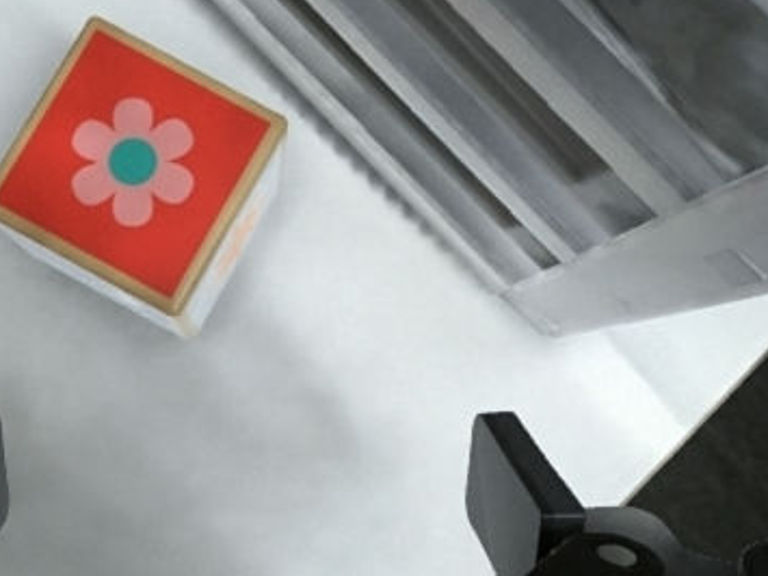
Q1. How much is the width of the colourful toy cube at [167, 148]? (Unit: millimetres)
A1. 70 mm

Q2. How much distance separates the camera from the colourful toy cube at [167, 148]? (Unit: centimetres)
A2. 22.0 cm

